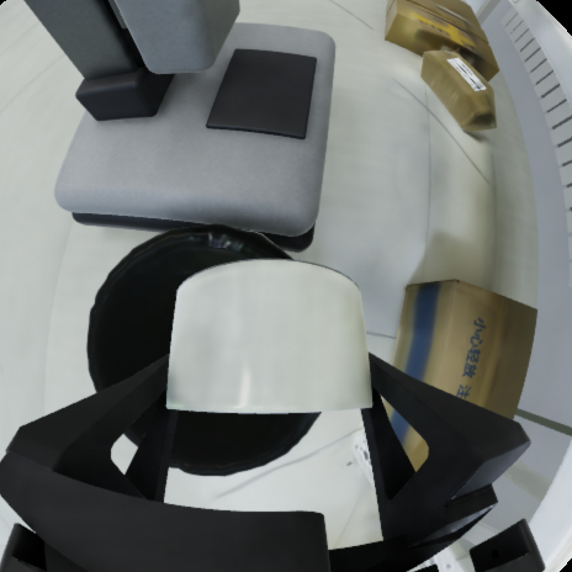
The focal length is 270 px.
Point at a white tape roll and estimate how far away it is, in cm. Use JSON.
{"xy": [298, 307], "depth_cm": 7.8}
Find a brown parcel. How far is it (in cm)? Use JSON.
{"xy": [453, 79], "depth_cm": 46.9}
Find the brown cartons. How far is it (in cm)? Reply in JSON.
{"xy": [433, 36], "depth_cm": 46.9}
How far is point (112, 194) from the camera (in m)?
0.35
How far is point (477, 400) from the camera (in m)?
0.38
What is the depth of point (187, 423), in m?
0.34
